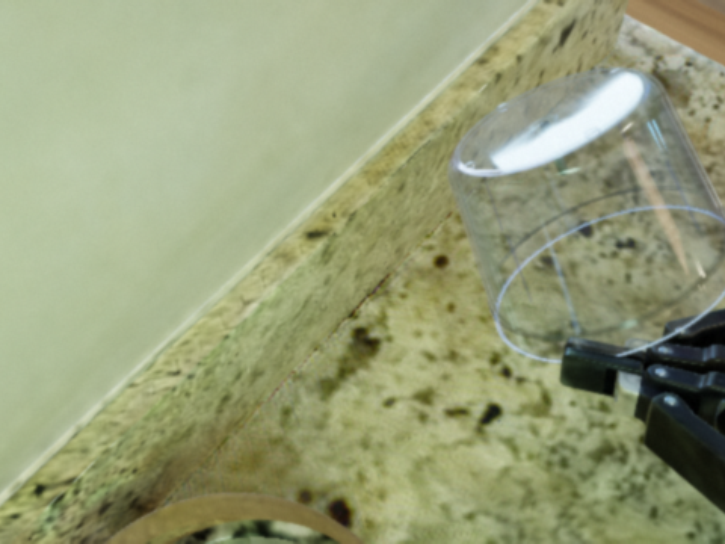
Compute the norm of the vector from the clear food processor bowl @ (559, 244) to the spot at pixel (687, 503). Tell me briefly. Around 18.6 cm.
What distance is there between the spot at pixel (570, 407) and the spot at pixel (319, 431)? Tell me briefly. The distance is about 15.0 cm.
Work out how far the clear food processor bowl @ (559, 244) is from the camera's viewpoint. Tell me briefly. 38.8 cm or so.
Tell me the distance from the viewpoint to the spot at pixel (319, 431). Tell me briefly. Around 49.9 cm.
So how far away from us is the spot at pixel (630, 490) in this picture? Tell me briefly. Maybe 47.3 cm.
